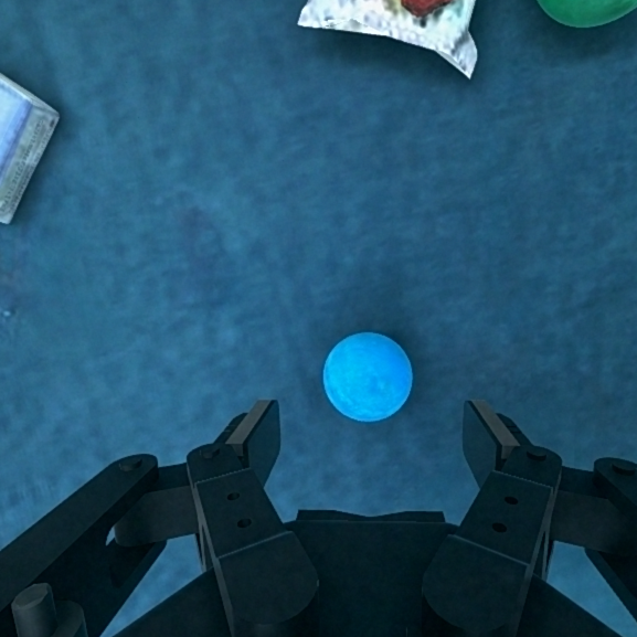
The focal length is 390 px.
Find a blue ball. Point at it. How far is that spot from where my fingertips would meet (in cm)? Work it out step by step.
Where the fingertips would meet: pixel (370, 423), depth ≈ 15.0 cm
Blue ball: pixel (354, 367), depth ≈ 20.1 cm
Ahead = object depth − fingertip depth = 20.1 − 15.0 = 5.1 cm
Right of the fingertips ≈ -0.6 cm
Down from the fingertips ≈ -1.6 cm
Total distance = √(ahead² + right² + down²) = √(5.1² + (-0.6)² + (-1.6)²) = 5.4 cm
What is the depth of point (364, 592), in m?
0.06
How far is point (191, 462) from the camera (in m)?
0.10
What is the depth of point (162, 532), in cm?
10.0
